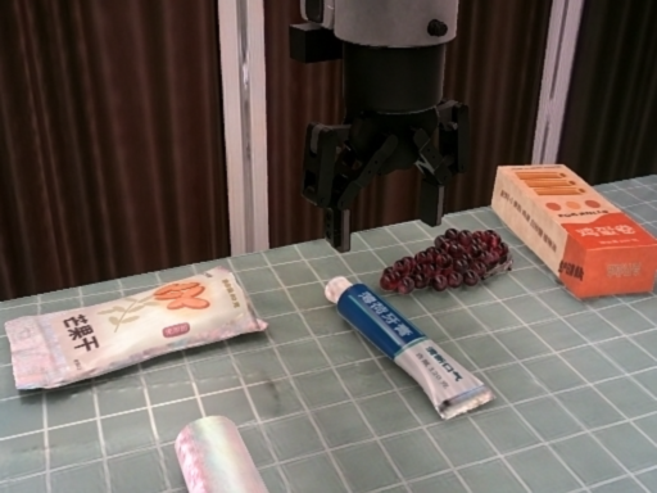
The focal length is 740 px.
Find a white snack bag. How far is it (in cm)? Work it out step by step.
Position in the image: (100, 348)
Edge pixels: (11, 359), (247, 298)
Apparent size = sqrt((247 - 11)^2 + (359 - 298)^2) = 244 px
Actual size ≈ 20.0 cm
Distance from the camera = focal length * actual size / apparent size = 740 * 20.0 / 244 = 60.7 cm
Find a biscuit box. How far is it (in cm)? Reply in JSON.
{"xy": [547, 218], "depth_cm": 77.7}
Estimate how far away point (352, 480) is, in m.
0.511
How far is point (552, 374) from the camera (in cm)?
62.1
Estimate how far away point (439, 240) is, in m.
0.806
